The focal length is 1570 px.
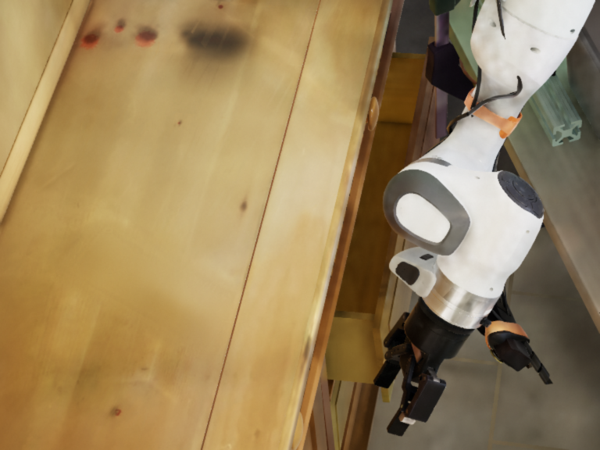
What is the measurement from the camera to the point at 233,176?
183.4 centimetres

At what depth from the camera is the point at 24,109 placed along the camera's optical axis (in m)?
1.85

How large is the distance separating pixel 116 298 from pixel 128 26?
0.42m

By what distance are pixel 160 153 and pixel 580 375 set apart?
104.6 centimetres

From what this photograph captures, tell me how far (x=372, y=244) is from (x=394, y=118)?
0.24 metres

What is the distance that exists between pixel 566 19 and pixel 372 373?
68.4 cm

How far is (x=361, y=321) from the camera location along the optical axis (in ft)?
6.85

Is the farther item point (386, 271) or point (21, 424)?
point (386, 271)

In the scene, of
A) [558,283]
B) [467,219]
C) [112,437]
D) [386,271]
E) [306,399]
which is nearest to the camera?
[112,437]

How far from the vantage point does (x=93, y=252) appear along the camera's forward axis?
5.840 feet

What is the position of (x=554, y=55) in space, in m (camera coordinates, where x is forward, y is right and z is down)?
(1.719, 0.279, -0.186)

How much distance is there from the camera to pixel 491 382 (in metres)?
2.63

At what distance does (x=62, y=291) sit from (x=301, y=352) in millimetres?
283

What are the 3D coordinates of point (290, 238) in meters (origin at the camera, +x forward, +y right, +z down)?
(1.773, -0.011, 0.015)

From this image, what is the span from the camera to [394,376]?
1.99 m

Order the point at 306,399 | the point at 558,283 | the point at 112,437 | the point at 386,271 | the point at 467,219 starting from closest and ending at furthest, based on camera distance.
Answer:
the point at 112,437 < the point at 467,219 < the point at 306,399 < the point at 386,271 < the point at 558,283

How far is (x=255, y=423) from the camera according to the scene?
1.63m

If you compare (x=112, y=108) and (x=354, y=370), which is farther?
(x=354, y=370)

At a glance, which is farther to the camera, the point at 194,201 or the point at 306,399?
the point at 306,399

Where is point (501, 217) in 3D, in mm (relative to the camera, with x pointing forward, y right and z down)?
(1783, 229, -8)

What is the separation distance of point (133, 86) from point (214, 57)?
10.8 cm

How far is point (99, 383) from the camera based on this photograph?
5.489 feet

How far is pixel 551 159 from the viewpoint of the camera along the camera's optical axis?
6.469 ft
